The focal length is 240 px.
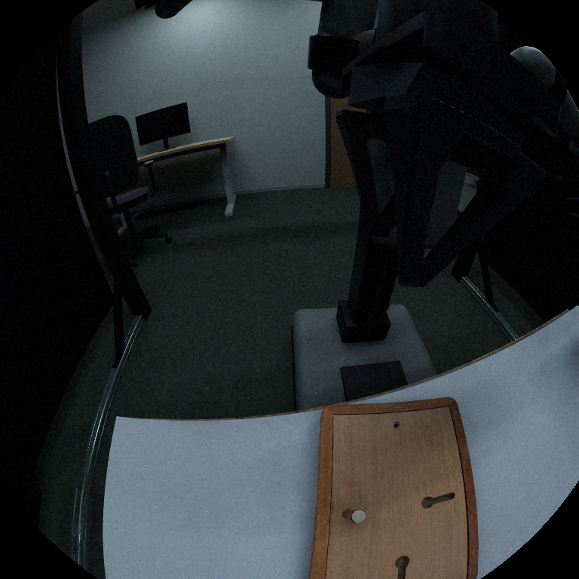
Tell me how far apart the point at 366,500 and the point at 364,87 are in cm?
22.7

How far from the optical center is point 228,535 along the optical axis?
0.331 ft

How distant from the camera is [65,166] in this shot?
0.619 metres

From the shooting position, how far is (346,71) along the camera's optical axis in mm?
89

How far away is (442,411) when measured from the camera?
0.495 ft

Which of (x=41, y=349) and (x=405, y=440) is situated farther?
(x=41, y=349)

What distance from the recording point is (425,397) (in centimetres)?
18.2

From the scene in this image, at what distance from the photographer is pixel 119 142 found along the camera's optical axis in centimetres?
108.0

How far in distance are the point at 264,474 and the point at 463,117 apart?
22.2cm

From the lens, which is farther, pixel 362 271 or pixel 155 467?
pixel 362 271

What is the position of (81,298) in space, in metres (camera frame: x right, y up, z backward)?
(-0.980, -0.044, -0.828)

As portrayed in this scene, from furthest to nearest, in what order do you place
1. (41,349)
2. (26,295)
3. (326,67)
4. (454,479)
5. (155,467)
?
1. (41,349)
2. (26,295)
3. (326,67)
4. (155,467)
5. (454,479)

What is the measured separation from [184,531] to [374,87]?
279mm

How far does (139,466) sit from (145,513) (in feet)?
0.142

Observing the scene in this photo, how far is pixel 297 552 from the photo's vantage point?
0.092 metres

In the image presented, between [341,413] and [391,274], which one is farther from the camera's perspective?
[391,274]

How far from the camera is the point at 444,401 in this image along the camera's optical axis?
0.157 meters

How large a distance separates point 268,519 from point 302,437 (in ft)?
0.243

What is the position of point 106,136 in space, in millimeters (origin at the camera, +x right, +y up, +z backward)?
(-1184, 989, -999)

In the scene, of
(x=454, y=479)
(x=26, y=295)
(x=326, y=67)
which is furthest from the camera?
(x=26, y=295)

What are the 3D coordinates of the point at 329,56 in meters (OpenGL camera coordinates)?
(0.055, 0.325, -0.218)

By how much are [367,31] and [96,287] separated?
1.382m

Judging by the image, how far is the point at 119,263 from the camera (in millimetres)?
906
